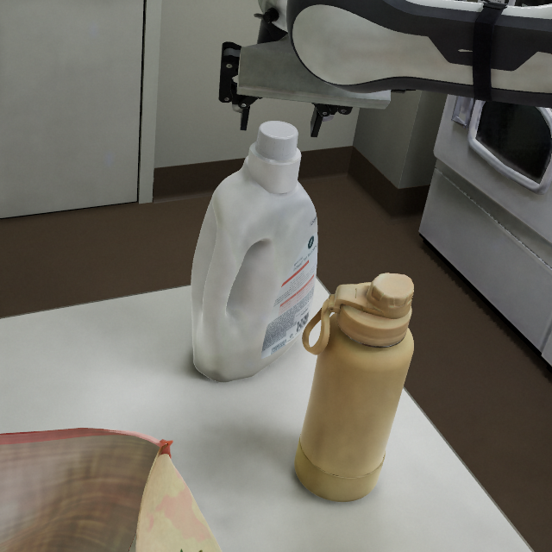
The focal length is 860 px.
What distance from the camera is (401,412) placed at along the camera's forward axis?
1034 millimetres

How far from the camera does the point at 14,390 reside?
98.4 centimetres

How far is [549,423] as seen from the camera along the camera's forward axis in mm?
2410

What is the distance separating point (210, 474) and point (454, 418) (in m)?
1.575

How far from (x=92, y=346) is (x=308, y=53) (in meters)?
0.564

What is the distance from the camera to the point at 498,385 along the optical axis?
2516 millimetres

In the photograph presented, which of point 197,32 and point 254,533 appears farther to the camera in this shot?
point 197,32

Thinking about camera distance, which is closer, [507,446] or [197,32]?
[507,446]

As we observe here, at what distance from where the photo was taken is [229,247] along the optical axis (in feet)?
3.015

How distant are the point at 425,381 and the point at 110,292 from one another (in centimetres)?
99.0

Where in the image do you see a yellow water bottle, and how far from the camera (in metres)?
(366, 348), 0.800 metres

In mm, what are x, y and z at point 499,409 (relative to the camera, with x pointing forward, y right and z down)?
(2433, 636, 379)

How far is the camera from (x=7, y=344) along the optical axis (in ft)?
3.427

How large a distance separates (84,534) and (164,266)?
90.11 inches

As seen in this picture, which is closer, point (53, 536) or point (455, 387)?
point (53, 536)

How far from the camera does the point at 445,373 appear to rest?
252.8 cm

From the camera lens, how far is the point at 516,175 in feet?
8.130

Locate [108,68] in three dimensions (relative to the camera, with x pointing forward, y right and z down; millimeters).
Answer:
(2723, -534, -660)
